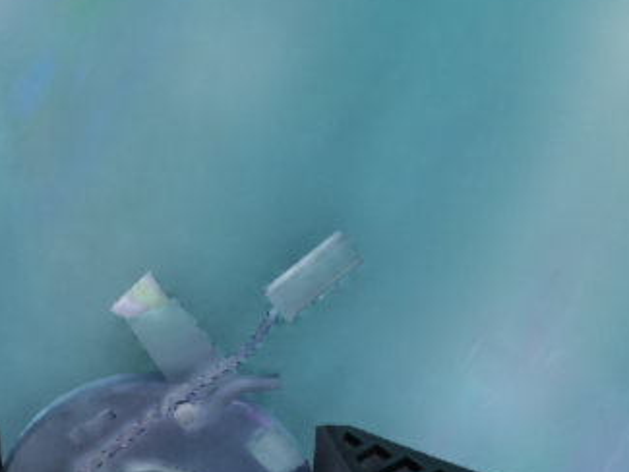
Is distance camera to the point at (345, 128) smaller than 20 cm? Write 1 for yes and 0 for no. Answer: 1
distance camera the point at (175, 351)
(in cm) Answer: Roughly 6.7 cm
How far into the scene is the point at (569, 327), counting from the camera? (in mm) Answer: Roughly 115 mm
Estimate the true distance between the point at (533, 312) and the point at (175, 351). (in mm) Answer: Roughly 74 mm
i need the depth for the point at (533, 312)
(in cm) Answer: Roughly 11.2 cm
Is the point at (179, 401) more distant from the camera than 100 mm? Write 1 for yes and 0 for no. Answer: 0
